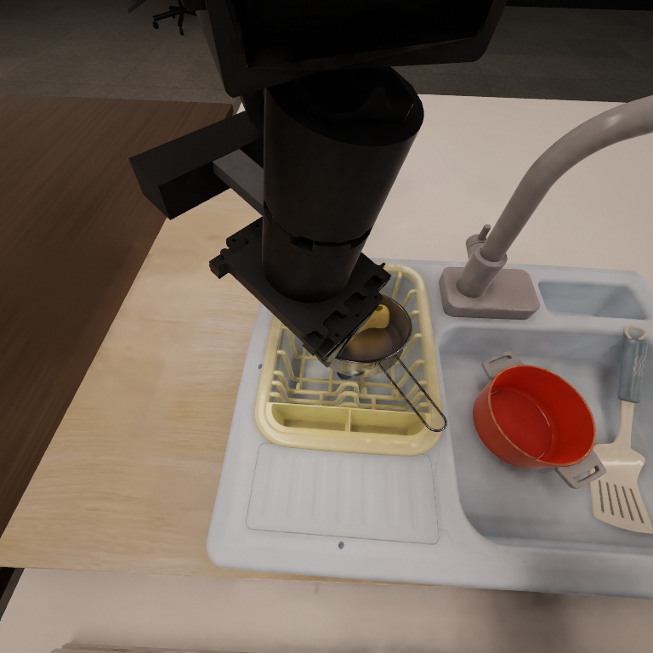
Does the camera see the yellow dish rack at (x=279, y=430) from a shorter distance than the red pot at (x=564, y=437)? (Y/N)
Y
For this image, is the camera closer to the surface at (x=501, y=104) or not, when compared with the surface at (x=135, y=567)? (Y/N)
N
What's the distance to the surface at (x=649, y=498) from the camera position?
around 0.272 m
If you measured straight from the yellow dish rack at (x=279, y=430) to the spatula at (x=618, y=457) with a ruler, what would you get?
around 0.306 m
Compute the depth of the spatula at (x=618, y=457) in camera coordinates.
around 0.278 m
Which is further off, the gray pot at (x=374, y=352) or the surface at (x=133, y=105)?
the surface at (x=133, y=105)
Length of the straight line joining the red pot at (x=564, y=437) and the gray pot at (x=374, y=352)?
around 0.191 m
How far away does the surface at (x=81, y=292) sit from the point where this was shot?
around 0.459 m
